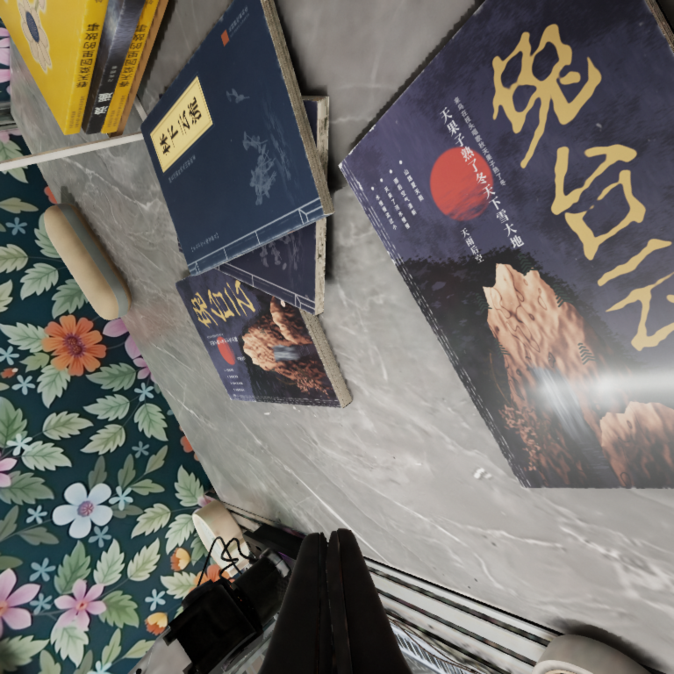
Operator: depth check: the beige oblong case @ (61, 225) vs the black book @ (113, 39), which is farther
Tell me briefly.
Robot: It's the beige oblong case.
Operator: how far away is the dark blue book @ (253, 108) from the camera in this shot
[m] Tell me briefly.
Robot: 0.274 meters.
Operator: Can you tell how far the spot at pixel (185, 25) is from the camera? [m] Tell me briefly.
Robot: Depth: 0.316 meters.
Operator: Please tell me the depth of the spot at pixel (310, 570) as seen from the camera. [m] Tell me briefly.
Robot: 0.081 meters.
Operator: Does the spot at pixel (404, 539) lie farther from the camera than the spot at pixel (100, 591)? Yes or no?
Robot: no
